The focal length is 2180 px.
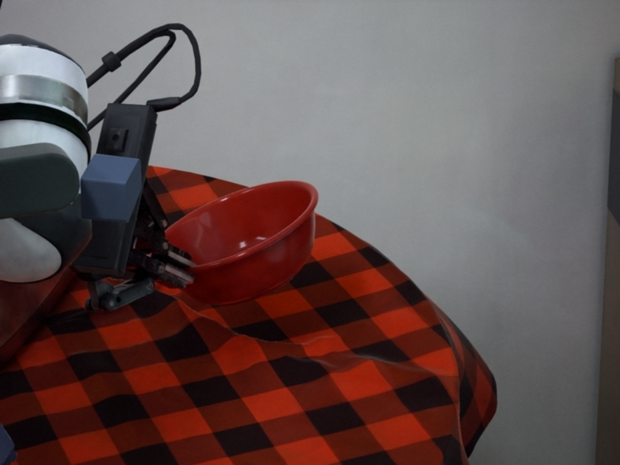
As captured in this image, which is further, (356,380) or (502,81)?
(502,81)

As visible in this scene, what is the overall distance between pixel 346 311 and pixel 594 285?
0.659 metres

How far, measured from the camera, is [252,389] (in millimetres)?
1876

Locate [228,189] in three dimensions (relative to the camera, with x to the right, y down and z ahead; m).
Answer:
(-0.083, -0.044, 2.208)

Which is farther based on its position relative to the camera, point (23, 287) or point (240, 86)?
point (240, 86)

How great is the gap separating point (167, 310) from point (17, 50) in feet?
1.520

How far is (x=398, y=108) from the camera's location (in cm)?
242.4

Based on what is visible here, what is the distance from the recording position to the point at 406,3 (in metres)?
2.366

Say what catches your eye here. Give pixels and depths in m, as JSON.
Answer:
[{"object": "red bowl", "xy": [261, 223], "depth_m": 1.959}]

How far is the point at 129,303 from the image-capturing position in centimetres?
201.0

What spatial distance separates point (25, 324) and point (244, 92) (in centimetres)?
53.2

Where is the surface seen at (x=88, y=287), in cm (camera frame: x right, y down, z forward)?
(-17.9, 4.5, 176.7)

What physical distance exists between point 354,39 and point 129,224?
76.6cm

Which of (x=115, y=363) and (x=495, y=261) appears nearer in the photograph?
(x=115, y=363)

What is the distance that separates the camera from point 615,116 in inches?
96.02

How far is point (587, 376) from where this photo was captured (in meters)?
2.629

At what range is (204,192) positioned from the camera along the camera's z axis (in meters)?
2.205

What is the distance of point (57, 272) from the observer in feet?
5.128
